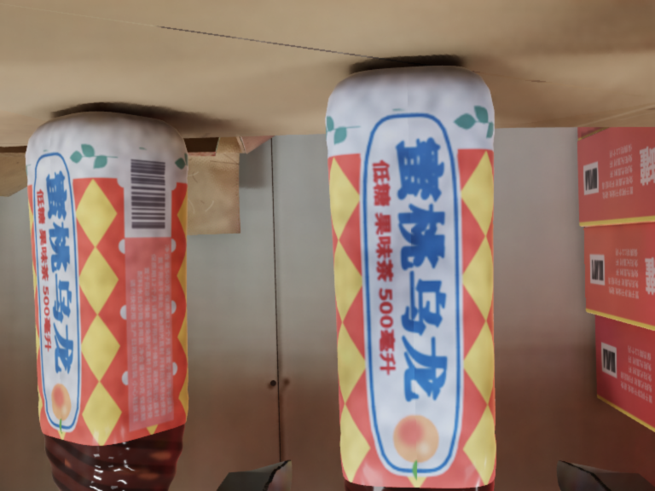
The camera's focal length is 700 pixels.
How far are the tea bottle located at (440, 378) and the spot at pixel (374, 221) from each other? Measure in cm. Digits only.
5.6

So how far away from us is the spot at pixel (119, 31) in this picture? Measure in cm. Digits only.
20.1

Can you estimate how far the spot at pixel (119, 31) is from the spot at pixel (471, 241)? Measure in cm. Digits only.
12.5

